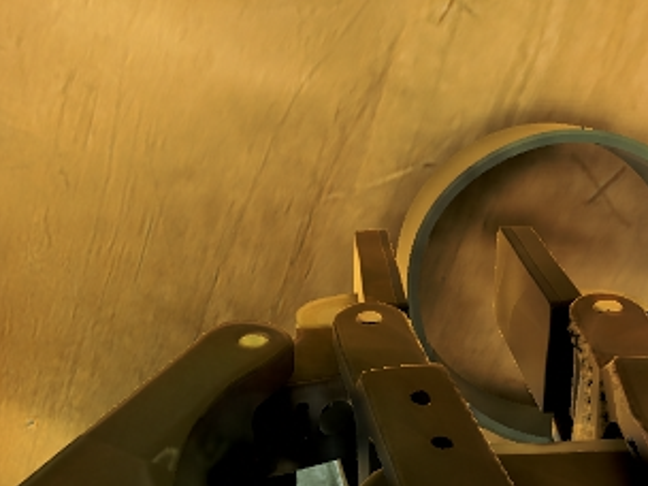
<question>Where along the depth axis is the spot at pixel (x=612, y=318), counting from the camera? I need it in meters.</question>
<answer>I'd say 0.126 m.</answer>
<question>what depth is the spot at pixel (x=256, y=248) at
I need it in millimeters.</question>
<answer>I'd say 236 mm.</answer>
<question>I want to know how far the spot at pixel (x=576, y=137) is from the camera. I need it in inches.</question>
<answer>Approximately 7.8 in.</answer>
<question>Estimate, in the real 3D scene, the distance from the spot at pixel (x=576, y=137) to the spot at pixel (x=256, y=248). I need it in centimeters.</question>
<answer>Approximately 9.3 cm.</answer>
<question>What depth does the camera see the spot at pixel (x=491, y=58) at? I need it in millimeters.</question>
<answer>It's 219 mm away.</answer>
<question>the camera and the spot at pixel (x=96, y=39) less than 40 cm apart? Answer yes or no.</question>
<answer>yes</answer>
